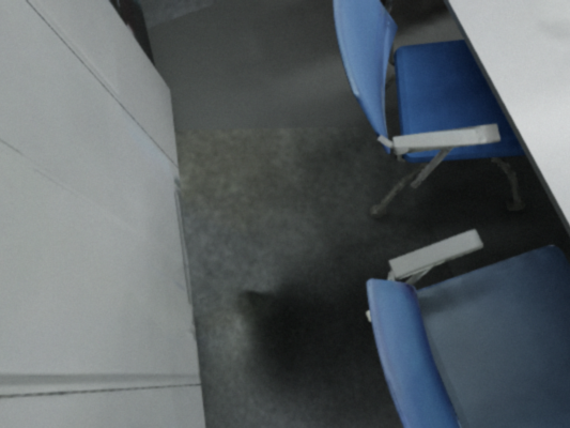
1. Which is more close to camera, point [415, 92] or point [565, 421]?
Closer: point [565, 421]
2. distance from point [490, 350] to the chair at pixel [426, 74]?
That's roughly 2.8 feet.
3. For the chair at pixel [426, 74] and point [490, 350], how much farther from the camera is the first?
The chair at pixel [426, 74] is farther by 1.0 feet.
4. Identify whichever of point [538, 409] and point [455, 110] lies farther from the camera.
Point [455, 110] is deeper.
